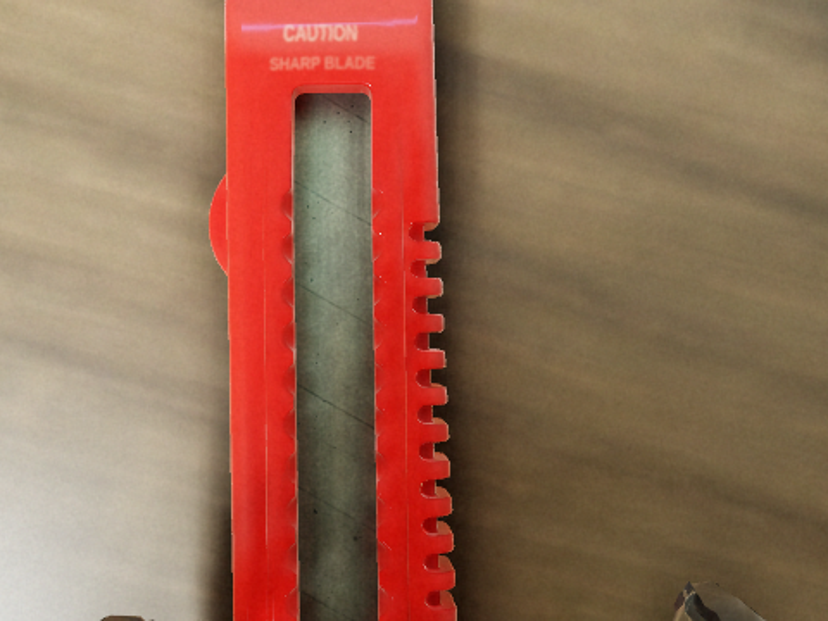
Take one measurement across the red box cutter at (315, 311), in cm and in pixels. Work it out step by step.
Physical size: about 2.2 cm
Endpoints: (227, 315), (427, 307)
Apparent size = sqrt((427 - 227)^2 + (315 - 307)^2) = 200 px
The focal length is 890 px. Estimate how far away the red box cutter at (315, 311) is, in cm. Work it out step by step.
Distance = focal length * physical size / apparent size = 890 * 2.2 / 200 = 9.8 cm
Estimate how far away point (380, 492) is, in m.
0.096
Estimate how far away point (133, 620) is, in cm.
8.9
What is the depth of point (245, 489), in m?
0.097
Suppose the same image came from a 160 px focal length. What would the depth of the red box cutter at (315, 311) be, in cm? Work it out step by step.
Distance = focal length * physical size / apparent size = 160 * 2.2 / 200 = 1.8 cm
